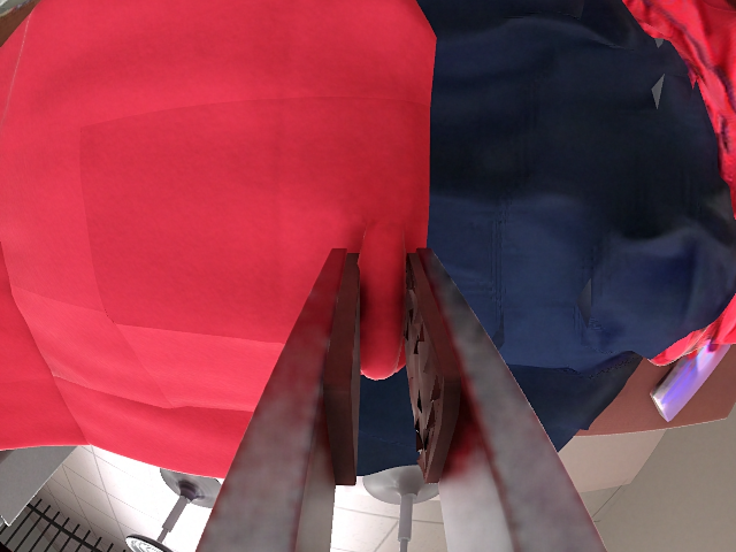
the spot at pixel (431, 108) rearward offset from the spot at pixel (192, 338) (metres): 0.08
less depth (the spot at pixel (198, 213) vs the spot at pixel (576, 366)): spot at pixel (198, 213)
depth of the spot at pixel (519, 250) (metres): 0.16
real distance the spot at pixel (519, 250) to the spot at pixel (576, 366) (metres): 0.11
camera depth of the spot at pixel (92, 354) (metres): 0.13
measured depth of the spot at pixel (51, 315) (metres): 0.11
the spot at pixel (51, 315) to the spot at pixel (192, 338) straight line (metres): 0.10
